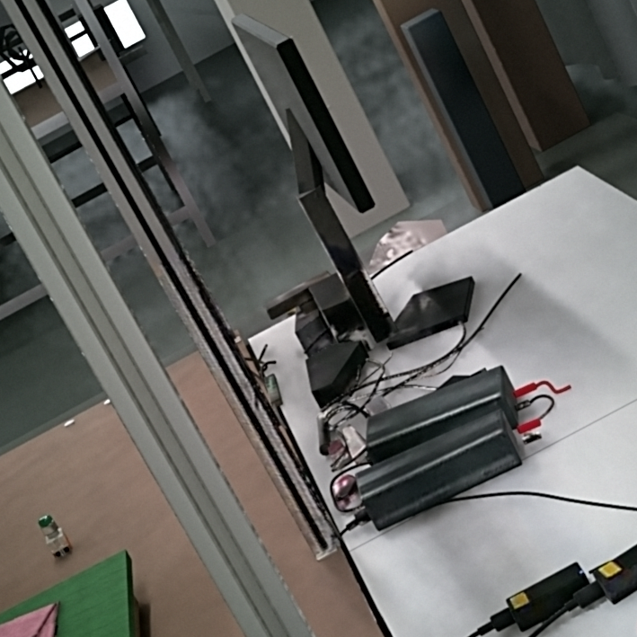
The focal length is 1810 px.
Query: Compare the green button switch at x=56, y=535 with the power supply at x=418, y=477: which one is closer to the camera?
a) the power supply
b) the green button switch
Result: a
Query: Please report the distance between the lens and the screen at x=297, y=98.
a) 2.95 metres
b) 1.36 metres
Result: a
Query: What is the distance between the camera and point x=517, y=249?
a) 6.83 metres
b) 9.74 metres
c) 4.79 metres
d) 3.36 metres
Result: d
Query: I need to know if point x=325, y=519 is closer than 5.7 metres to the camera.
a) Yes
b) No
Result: a
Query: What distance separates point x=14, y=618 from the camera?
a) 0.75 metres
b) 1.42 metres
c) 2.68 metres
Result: c
